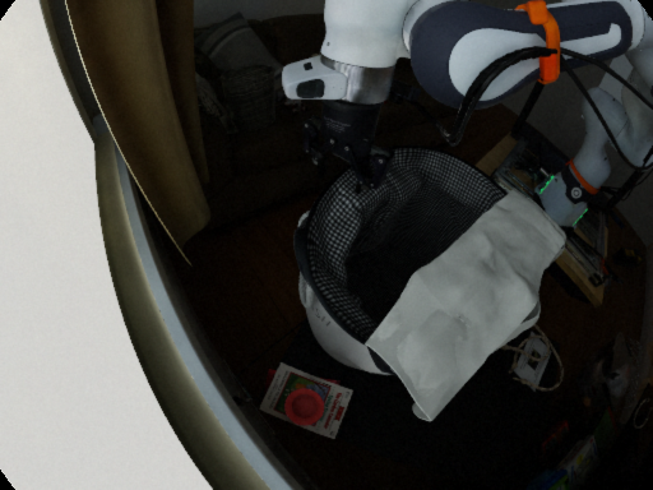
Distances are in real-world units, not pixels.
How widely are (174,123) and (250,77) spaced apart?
101.3cm

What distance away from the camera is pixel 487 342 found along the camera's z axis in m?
0.273

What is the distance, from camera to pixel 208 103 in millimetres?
866

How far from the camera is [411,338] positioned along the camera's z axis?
0.893ft

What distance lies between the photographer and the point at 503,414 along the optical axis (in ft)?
1.937

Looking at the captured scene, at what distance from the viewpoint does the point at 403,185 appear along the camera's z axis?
1.540 feet

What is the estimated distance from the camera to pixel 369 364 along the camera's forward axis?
397mm

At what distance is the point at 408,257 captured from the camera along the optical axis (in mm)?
764

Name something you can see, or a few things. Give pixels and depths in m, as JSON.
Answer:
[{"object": "white cloth", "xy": [505, 267], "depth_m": 0.318}, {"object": "red cup", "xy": [300, 405], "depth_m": 0.555}]

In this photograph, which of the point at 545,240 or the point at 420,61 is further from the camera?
the point at 545,240

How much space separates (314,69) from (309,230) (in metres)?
0.207

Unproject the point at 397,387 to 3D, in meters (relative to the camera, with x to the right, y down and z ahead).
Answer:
(0.189, 0.379, 0.643)

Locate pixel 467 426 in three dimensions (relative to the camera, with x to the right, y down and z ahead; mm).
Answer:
(397, 511, 577)

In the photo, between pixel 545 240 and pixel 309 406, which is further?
pixel 309 406

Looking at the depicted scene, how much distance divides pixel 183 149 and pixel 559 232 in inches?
25.56

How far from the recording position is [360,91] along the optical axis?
10.28 inches

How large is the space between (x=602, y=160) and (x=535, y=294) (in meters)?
0.514

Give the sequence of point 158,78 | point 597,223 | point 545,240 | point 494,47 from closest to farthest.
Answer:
point 494,47 < point 158,78 < point 545,240 < point 597,223
